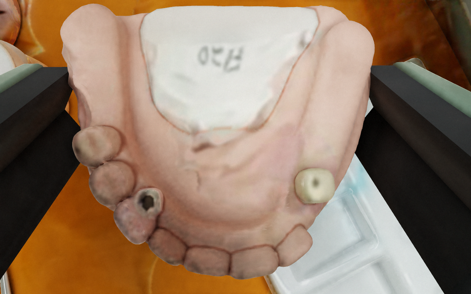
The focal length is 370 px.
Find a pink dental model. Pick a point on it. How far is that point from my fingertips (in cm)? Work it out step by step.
Where the fingertips would meet: pixel (220, 94), depth ≈ 10.0 cm
Pink dental model: pixel (259, 149), depth ≈ 7.7 cm
Ahead = object depth − fingertip depth = 7.7 − 10.0 = -2.3 cm
Right of the fingertips ≈ 0.9 cm
Down from the fingertips ≈ 1.5 cm
Total distance = √(ahead² + right² + down²) = √((-2.3)² + 0.9² + 1.5²) = 2.9 cm
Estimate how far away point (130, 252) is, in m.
0.213
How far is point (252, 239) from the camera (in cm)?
6.5
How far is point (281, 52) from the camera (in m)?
0.082
